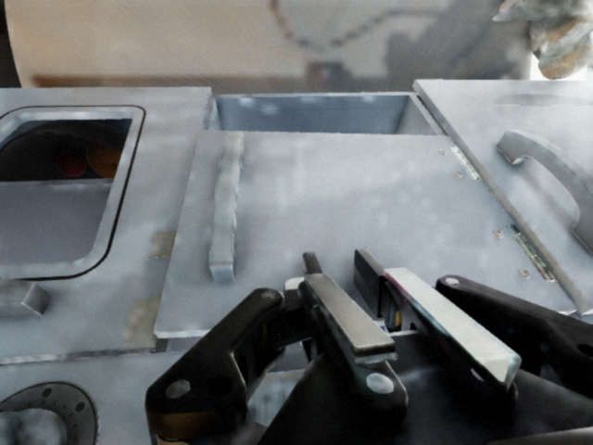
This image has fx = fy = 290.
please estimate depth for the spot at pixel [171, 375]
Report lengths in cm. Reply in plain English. The spot at pixel [171, 375] is at a depth of 7.3 cm.
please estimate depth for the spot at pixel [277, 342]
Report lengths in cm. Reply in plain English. The spot at pixel [277, 342] is at a depth of 11.0 cm.
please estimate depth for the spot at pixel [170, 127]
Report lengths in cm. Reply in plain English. The spot at pixel [170, 127] is at a depth of 28.1 cm.
